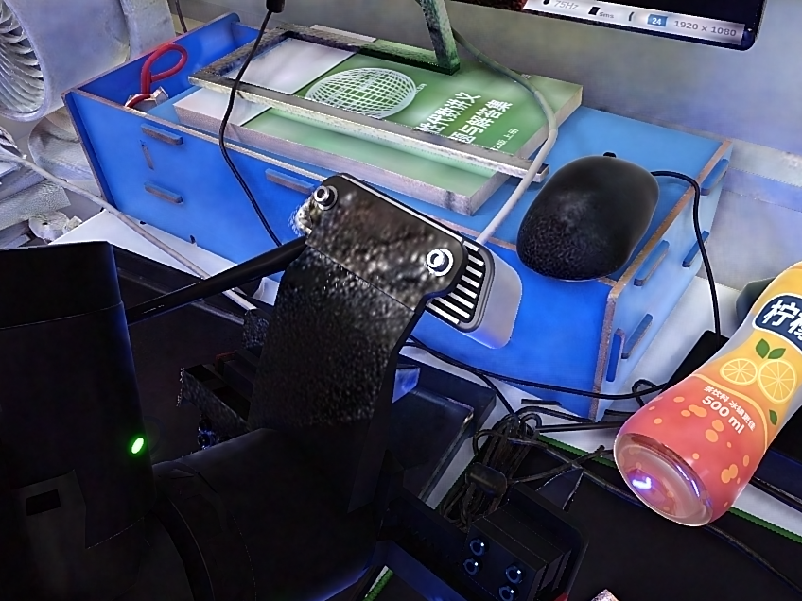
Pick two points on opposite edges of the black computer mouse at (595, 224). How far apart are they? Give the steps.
True span ≈ 6.3 cm
Edges: (541, 190), (634, 248)
Span in pixels = √((634 − 541)² + (248 − 190)²) = 110 px
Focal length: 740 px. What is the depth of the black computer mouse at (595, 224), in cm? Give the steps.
Distance = focal length × true span / span in pixels = 740 × 6.3 / 110 = 42.4 cm
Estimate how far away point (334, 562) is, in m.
0.21
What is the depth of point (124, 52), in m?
0.73
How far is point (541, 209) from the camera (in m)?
0.42
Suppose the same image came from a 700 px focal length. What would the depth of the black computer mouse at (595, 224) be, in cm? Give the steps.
Distance = focal length × true span / span in pixels = 700 × 6.3 / 110 = 40.1 cm
